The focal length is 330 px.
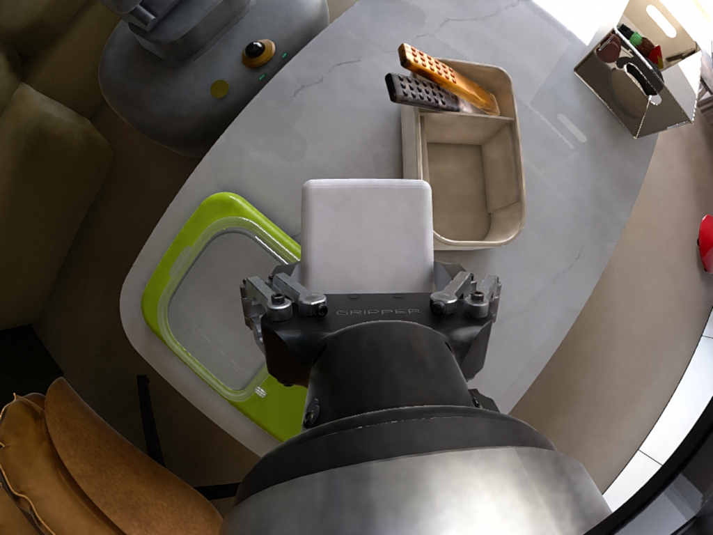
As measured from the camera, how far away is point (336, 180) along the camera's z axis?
0.697ft

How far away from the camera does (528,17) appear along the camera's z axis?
0.41 metres

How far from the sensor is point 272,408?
38.3 cm

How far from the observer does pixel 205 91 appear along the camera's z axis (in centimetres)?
51.6

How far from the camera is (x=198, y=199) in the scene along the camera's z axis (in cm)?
41.0

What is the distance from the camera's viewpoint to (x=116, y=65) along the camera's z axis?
1.671ft

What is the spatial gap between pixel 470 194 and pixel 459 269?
0.26m

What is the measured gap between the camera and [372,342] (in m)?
0.08

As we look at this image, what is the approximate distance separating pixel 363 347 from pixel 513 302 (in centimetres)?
39.7

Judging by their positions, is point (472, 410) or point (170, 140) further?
point (170, 140)

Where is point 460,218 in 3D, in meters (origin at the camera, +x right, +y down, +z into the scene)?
(0.136, -0.064, 0.407)

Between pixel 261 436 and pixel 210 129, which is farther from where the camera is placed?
pixel 210 129

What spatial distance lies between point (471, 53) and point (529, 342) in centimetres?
44.6

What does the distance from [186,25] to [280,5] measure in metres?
0.20

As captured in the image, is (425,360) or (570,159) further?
(570,159)

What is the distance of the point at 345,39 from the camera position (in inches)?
16.08

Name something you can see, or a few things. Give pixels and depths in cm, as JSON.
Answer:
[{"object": "orange remote control", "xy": [472, 92], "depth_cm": 32.3}, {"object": "smoky grey storage box", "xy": [630, 109], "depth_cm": 36.5}, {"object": "black remote control", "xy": [448, 101], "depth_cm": 31.6}]

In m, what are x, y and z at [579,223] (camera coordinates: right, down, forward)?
(0.341, -0.067, 0.414)
